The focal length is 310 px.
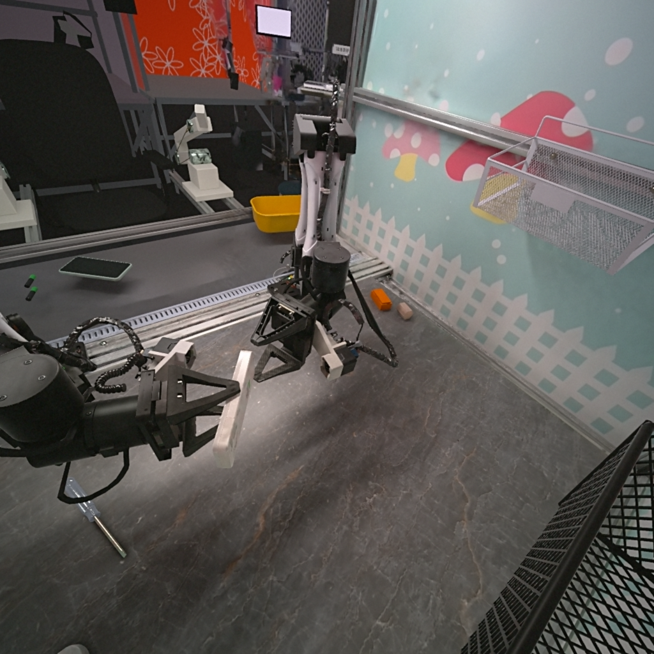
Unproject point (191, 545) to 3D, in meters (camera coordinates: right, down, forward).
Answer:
(-0.182, 0.293, 0.413)

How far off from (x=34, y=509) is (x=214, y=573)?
0.27 meters

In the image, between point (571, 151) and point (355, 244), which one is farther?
point (355, 244)

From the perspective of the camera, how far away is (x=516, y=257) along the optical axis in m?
0.68

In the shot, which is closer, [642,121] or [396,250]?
[642,121]

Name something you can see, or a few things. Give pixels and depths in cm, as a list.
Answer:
- phone [106, 273]: 79.4 cm
- white remote control [239, 405]: 35.5 cm
- black wire basket [538, 571]: 11.6 cm
- white wire basket [550, 197]: 45.6 cm
- screwdriver [91, 515]: 41.3 cm

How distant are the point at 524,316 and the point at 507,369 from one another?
0.15 metres

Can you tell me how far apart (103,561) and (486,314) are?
85.8 cm

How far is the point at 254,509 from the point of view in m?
0.45

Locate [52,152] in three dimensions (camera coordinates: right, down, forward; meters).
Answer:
(-1.375, -0.873, 1.544)

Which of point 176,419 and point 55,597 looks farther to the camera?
point 55,597

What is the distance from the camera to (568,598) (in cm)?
15.0

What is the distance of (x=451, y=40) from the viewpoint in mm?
643

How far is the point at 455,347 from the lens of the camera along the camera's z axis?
0.75 meters

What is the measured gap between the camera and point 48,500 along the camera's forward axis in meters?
0.43

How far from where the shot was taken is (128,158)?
5.773 ft

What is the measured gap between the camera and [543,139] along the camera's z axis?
0.54 metres

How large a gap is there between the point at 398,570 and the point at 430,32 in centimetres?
101.5
